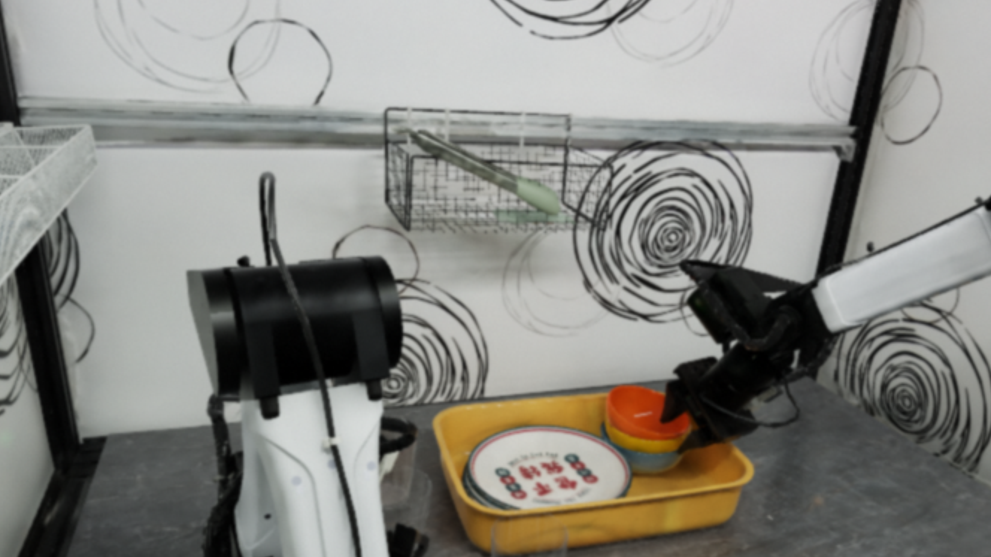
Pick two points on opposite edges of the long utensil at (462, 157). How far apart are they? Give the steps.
Real span ~ 21.4 cm
Edges: (397, 125), (559, 206)
Span in the image = sqrt((559 - 397)**2 + (206 - 125)**2) = 181 px
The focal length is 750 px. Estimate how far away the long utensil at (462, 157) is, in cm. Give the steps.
Depth = focal length * real span / span in the image = 750 * 21.4 / 181 = 88.7 cm
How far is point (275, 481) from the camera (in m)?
0.367
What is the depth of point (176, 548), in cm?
78.7
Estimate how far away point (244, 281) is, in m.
0.359
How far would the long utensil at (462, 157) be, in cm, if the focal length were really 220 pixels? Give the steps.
Depth = focal length * real span / span in the image = 220 * 21.4 / 181 = 26.0 cm
